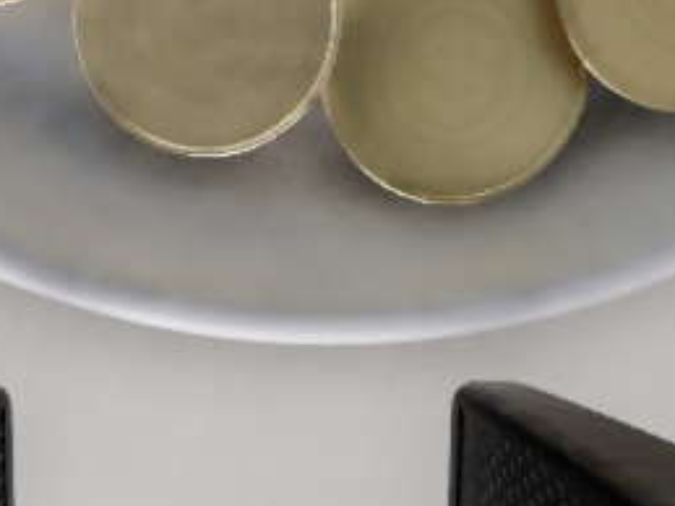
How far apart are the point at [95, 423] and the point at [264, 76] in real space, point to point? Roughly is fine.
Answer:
around 5 cm
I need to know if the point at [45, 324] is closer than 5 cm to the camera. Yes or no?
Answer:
no
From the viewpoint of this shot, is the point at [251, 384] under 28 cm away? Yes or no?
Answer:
yes
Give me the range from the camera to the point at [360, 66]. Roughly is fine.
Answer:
around 10 cm
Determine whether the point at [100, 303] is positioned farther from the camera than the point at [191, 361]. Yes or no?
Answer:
no
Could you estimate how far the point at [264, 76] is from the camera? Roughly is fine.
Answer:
around 10 cm
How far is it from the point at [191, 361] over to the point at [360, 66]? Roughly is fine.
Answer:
around 5 cm
